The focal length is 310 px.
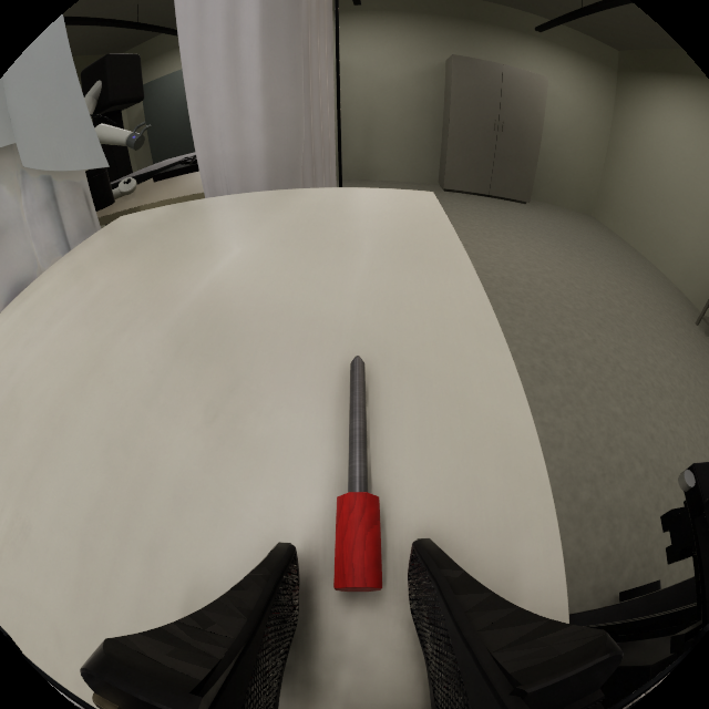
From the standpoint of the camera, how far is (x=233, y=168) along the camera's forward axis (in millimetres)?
473

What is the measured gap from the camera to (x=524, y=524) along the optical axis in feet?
0.342

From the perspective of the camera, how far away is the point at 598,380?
3.696 feet

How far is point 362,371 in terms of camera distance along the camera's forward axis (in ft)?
0.527

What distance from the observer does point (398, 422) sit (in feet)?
0.480

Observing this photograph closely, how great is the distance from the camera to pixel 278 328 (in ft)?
0.657

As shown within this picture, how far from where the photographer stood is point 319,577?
94 millimetres

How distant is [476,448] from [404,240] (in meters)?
0.236

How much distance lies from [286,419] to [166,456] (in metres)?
0.066

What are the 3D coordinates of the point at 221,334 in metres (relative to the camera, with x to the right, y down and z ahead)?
(-0.091, -0.014, 0.197)

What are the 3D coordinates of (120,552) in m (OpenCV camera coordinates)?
(-0.105, 0.088, 0.090)

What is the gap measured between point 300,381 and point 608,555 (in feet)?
3.681

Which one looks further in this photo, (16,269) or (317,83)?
(317,83)

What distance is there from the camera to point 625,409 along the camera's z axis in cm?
99.5

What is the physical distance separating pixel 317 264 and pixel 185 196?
1.774 feet

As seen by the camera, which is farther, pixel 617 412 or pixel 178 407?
pixel 617 412

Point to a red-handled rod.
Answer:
[366, 550]
